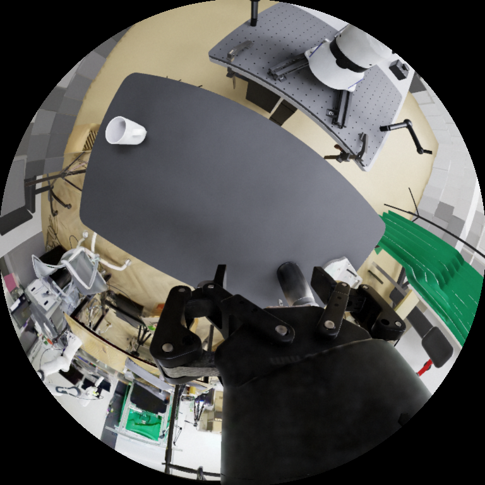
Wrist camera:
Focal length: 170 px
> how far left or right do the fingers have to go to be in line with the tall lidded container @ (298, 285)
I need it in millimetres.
160 millimetres to the right.
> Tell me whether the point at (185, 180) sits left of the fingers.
yes
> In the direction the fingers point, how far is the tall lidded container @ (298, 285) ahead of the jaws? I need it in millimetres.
Estimated 285 millimetres.
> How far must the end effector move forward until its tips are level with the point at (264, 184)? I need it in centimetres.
Close to 38.6 centimetres.
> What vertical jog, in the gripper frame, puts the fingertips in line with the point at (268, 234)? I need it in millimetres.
You'd move 65 millimetres down.
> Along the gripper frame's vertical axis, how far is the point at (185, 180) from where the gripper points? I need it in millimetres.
The gripper should go 123 millimetres up.
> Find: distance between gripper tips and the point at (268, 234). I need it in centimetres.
The gap is 42.2 centimetres.
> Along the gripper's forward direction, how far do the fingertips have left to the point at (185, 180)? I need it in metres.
0.384 metres.
